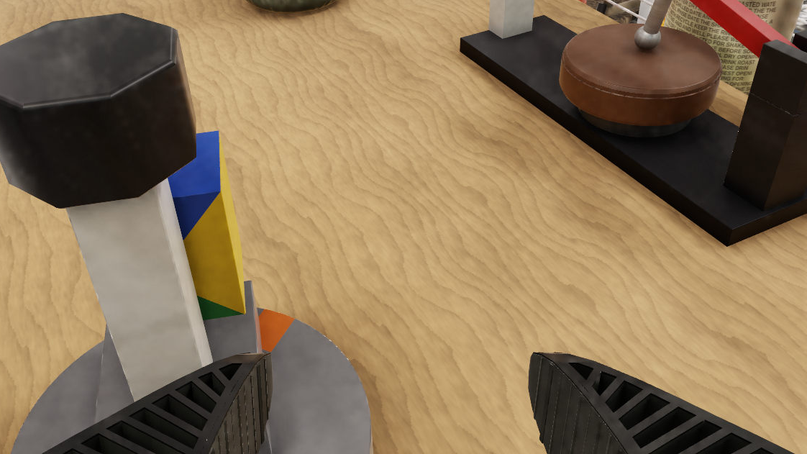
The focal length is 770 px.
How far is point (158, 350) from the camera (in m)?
0.159
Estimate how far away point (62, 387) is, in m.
0.202
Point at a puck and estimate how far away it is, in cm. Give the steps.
Position in the image: (627, 77)
Endpoints: (561, 65), (719, 84)
Span in the image = √((719 - 561)² + (84 - 65)²) = 159 px
True span ≈ 5.9 cm
Depth = focal length · true span / span in the image = 770 · 5.9 / 159 = 28.6 cm
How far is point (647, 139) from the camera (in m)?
0.309
